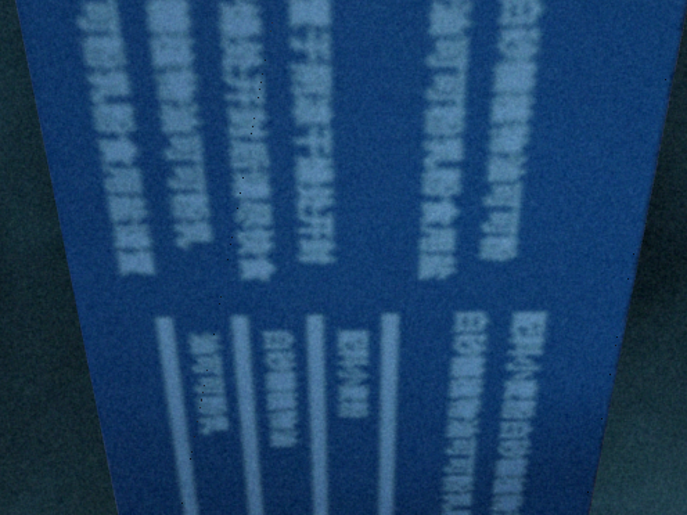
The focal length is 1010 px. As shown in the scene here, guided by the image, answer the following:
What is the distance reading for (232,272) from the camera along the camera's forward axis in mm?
88

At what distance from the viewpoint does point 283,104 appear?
79mm

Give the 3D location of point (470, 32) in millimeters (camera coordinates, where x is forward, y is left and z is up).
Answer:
(75, -9, 17)

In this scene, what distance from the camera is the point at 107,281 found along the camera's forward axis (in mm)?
89

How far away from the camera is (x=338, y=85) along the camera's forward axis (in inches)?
3.05

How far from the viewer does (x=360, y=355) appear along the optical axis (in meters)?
0.094

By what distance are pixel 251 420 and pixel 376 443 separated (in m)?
0.013

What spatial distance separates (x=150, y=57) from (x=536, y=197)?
0.033m

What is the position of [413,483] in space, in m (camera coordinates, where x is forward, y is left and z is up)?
(0.104, -0.007, -0.024)

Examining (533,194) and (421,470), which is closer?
(533,194)

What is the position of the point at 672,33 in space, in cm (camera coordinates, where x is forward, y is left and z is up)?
(7.5, -2.4, 1.7)

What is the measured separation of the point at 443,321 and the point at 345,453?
2.0 centimetres

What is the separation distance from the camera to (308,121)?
7.9cm

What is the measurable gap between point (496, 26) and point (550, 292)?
26 millimetres

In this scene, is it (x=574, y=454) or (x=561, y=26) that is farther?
(x=574, y=454)

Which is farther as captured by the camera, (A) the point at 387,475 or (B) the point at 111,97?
(A) the point at 387,475

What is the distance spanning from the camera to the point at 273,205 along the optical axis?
84mm

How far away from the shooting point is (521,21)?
7.4 cm

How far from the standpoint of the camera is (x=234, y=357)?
94mm

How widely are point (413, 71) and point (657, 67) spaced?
18mm
